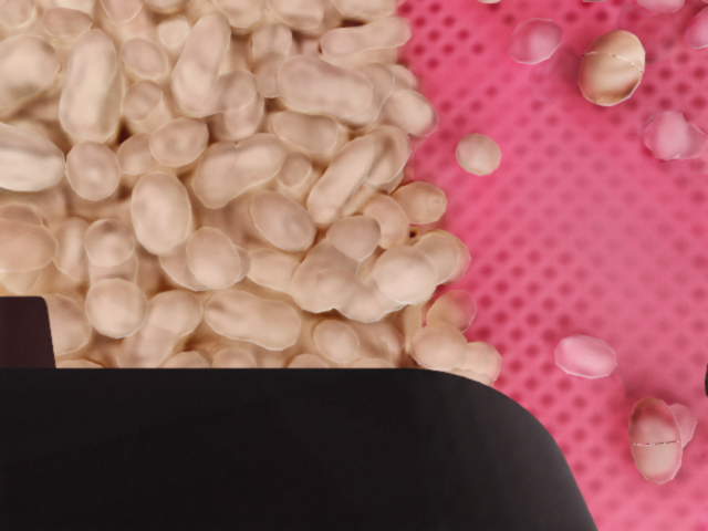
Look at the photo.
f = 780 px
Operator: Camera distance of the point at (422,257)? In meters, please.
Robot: ~0.191 meters
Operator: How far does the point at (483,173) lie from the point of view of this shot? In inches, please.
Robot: ~8.2 inches
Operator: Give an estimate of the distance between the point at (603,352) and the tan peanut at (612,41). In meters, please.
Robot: ~0.079 meters
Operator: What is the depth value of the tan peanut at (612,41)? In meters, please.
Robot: ~0.197 meters
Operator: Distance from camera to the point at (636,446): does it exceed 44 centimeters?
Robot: no
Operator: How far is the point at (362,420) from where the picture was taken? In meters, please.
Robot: ~0.022 meters
